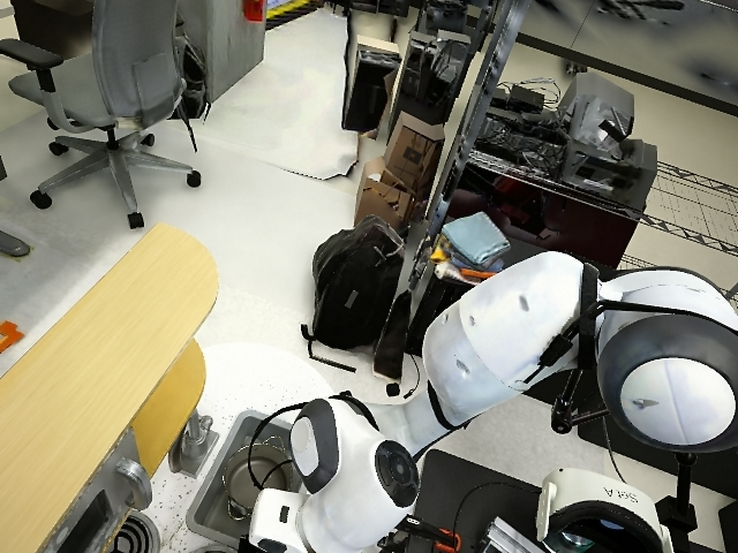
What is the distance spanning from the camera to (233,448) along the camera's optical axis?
1.034 m

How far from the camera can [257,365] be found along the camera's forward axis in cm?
115.0

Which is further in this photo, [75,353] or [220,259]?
[220,259]

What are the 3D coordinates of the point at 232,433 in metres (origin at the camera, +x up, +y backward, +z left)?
(-0.314, -1.025, 0.273)

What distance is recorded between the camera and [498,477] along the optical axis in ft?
3.060

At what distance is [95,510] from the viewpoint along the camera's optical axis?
23.18 inches

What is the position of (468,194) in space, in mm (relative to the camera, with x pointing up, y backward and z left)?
(322, -2003, -389)

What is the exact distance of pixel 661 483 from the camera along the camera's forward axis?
1.829m

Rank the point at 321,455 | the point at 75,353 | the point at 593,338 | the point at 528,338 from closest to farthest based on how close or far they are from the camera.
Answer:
the point at 593,338 < the point at 528,338 < the point at 321,455 < the point at 75,353

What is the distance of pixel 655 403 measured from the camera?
357 millimetres

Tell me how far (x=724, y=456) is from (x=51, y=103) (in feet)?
8.354

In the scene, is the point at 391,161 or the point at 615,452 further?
the point at 391,161

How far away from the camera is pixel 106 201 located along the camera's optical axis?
2.224 meters

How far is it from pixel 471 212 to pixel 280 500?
1.615 metres

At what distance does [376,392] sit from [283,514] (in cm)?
125.5

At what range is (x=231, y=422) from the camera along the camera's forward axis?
1.044 metres

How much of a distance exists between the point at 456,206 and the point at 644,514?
4.714 ft
